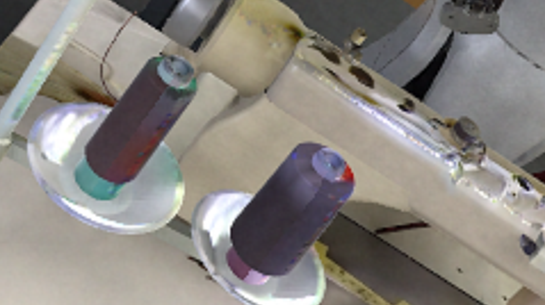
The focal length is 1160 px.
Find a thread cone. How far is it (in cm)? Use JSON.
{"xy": [283, 196], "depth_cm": 87.0}
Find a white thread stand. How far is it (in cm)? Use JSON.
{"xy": [131, 205], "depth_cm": 90.5}
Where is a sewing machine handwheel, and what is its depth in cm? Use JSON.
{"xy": [208, 5], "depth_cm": 111.5}
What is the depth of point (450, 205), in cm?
113.9
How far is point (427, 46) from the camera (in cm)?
150.5
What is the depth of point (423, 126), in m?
1.14
